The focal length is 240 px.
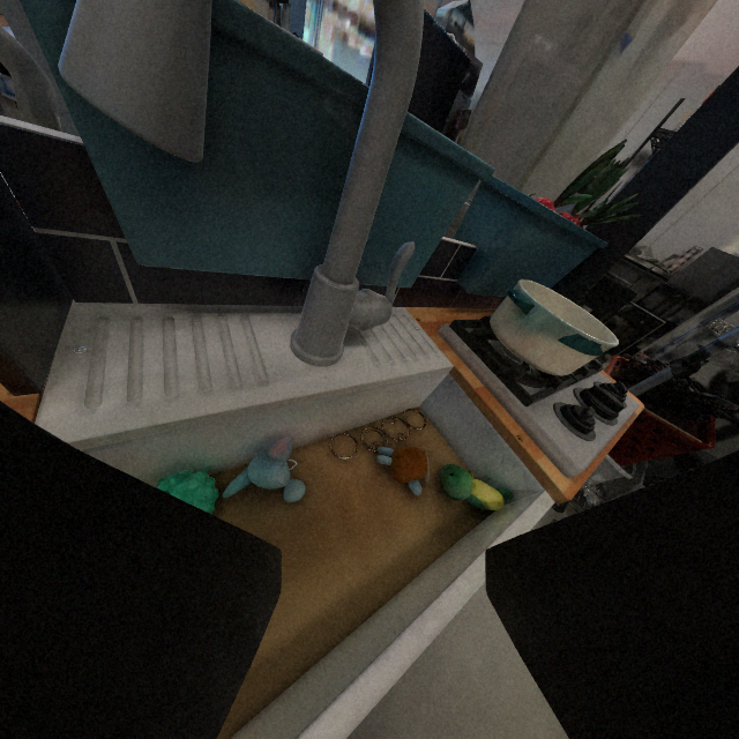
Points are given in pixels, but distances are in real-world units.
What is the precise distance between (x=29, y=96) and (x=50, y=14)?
670mm

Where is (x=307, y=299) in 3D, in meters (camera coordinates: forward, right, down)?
(0.182, -0.048, -0.054)

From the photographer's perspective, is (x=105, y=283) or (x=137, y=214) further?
(x=105, y=283)

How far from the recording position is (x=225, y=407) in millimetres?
159

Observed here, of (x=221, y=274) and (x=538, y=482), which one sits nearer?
(x=221, y=274)

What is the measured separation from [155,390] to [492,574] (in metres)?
0.193

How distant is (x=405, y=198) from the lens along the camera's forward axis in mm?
184

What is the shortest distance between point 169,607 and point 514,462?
28.9 centimetres

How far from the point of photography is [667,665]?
0.026 metres

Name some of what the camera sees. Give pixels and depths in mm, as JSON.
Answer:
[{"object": "brown toy", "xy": [409, 456], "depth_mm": 256}, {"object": "teal planter", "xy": [510, 244], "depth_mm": 285}, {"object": "light blue toy", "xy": [276, 469], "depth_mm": 211}, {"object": "radish", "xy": [576, 183], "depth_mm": 285}, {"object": "cooking pot", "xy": [565, 344], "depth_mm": 245}, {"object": "green plush toy", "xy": [455, 486], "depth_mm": 245}]

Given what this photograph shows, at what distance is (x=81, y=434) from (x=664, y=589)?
0.207 meters

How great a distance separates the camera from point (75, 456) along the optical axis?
2.1 cm

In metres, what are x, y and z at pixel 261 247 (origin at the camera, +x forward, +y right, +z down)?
(0.167, -0.076, -0.086)

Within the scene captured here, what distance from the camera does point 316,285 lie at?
16.9cm

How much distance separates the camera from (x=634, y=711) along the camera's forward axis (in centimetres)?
2.9

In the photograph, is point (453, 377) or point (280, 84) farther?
point (453, 377)

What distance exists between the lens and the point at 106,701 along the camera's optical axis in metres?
0.023

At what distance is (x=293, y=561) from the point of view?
188 millimetres
